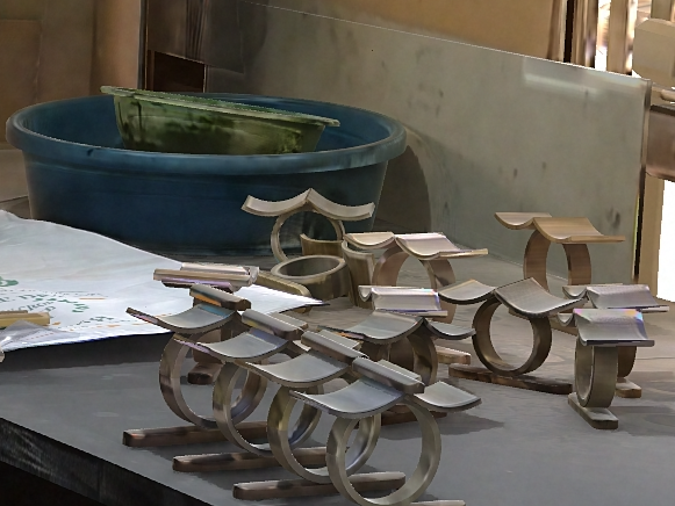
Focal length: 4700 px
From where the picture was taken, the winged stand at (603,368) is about 3.53 m away.
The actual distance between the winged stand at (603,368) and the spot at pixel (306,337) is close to 0.35 m.
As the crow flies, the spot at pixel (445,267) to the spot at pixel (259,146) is 0.55 m.
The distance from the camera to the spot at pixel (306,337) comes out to 3.26 m.
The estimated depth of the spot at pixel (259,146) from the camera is 4.29 m.
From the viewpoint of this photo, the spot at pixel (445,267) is 3.77 m away.
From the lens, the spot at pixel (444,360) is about 3.75 m away.
